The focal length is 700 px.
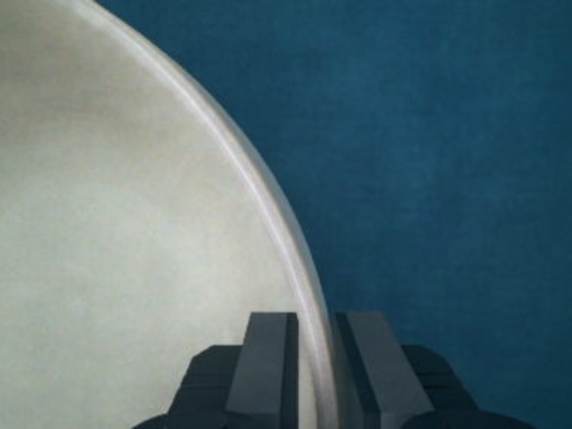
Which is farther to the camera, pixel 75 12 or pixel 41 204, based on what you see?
pixel 41 204

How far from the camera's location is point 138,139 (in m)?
0.13

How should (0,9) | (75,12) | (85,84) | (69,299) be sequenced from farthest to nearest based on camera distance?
(69,299) > (85,84) > (0,9) > (75,12)

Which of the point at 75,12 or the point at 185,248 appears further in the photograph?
the point at 185,248

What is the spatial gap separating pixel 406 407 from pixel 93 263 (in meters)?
0.09

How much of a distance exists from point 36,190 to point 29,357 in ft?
0.12

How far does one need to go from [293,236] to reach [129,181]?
0.07m

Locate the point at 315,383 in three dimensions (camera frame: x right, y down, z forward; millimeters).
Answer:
(3, 19, 76)

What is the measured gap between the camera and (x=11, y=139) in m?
0.14

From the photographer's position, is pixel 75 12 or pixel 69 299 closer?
pixel 75 12

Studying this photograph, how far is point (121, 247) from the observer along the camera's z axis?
5.47 inches

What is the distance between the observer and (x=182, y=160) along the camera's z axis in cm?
12.6

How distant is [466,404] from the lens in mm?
75

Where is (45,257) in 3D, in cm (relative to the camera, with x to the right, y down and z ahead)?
(-4.9, 0.9, 14.3)

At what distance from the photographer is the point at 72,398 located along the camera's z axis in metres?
0.14

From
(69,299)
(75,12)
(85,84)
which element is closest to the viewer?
(75,12)

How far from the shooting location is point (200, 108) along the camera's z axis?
75 millimetres

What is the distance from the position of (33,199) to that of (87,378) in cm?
3.9

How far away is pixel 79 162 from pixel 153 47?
6.5cm

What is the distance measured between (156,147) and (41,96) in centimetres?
2.3

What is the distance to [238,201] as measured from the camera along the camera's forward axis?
121 mm

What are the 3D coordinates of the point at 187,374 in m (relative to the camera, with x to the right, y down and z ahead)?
(-0.012, 0.019, 0.084)

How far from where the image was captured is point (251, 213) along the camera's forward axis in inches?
4.65
